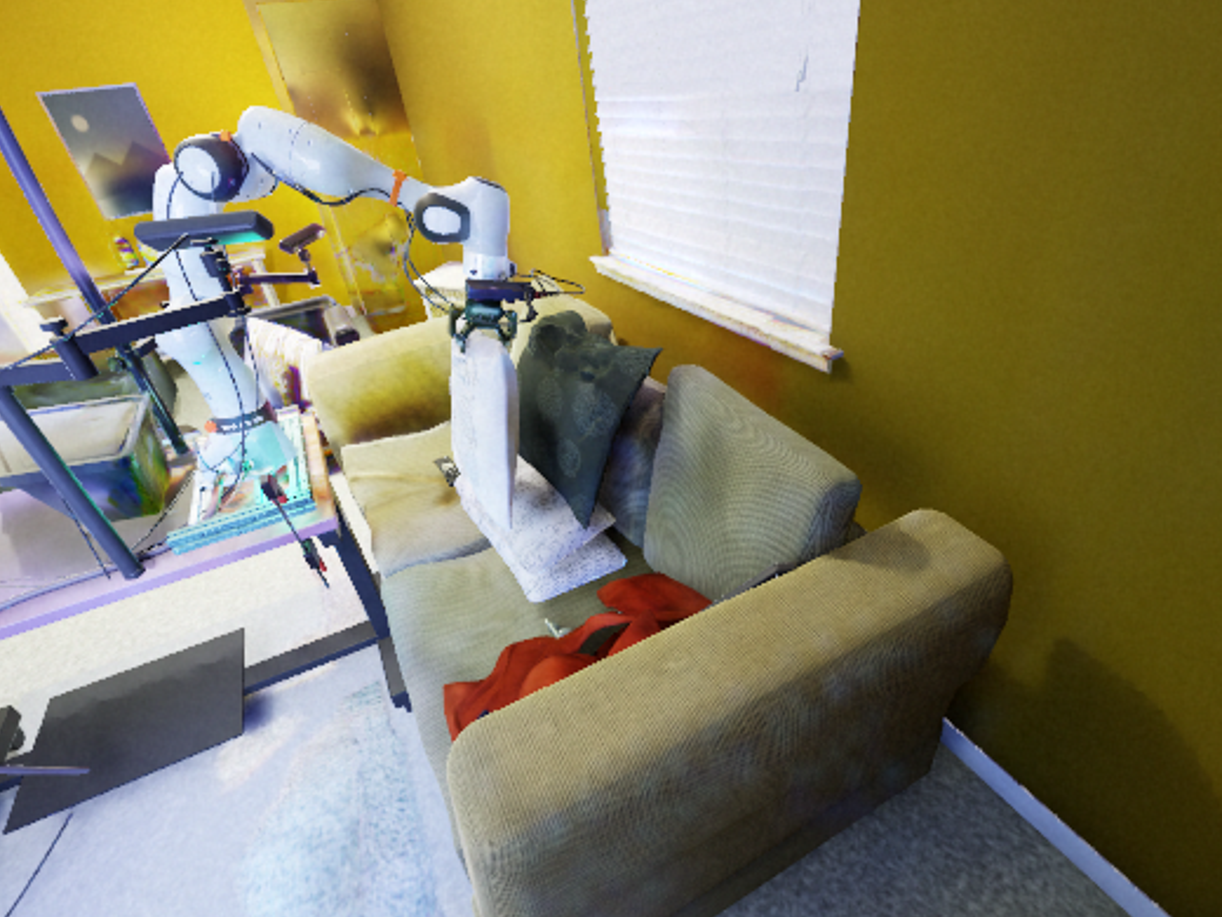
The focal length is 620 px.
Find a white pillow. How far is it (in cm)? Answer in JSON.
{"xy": [482, 389], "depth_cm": 124.8}
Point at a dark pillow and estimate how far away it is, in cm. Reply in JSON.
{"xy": [562, 417], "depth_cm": 143.4}
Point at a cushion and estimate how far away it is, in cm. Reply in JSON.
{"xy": [713, 501], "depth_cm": 121.3}
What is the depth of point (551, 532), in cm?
145.7
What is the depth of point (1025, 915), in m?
1.212
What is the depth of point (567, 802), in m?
0.756
